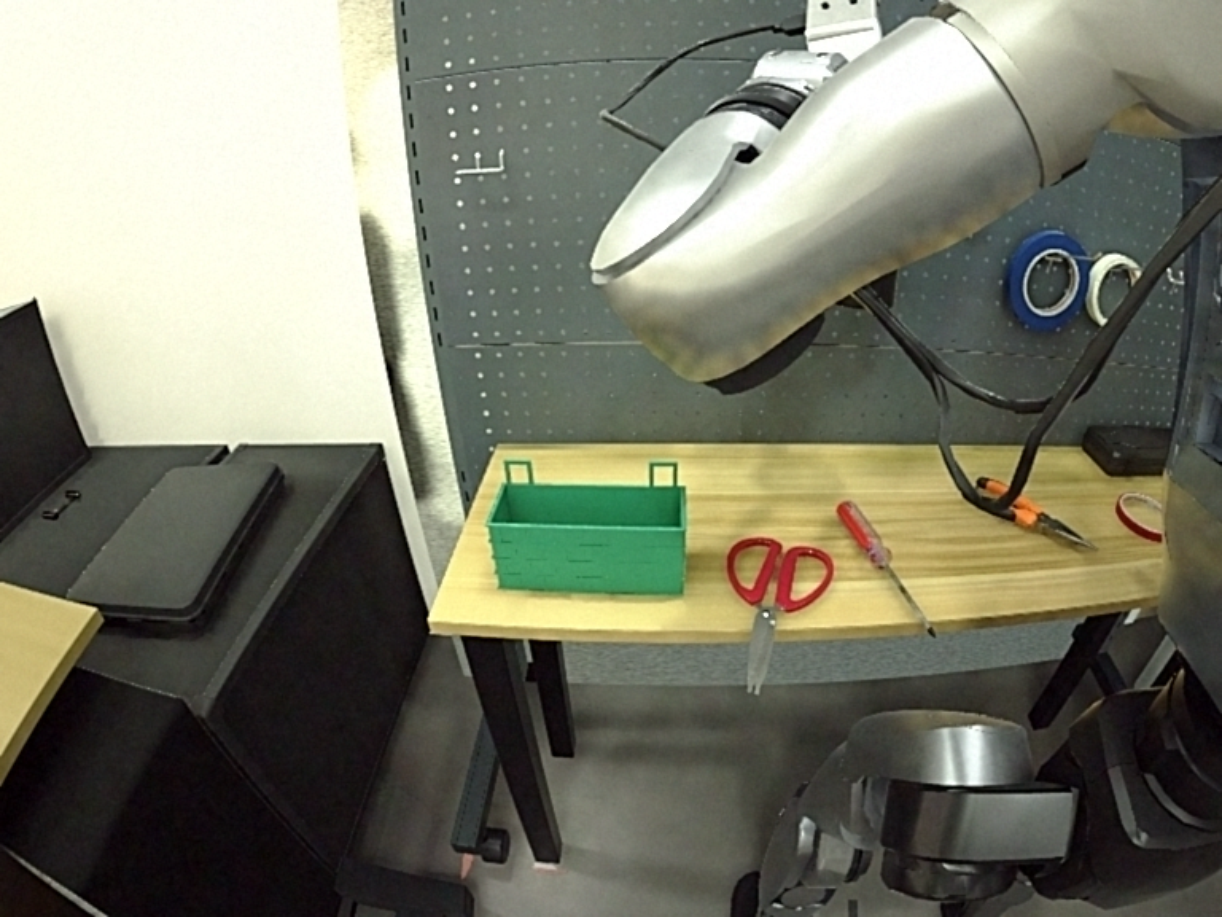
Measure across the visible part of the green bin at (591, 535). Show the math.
Physical span ≈ 15.9 cm
Edges: (485, 525), (687, 529)
Span in pixels = √((687 - 485)² + (529 - 525)²) = 202 px
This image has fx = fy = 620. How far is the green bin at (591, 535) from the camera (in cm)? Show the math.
Depth = focal length · physical span / span in pixels = 620 · 15.9 / 202 = 48.8 cm
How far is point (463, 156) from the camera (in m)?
0.568
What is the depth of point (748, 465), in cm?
68.0
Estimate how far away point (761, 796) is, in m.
0.912
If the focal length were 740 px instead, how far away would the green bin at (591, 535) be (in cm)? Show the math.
Depth = focal length · physical span / span in pixels = 740 · 15.9 / 202 = 58.2 cm
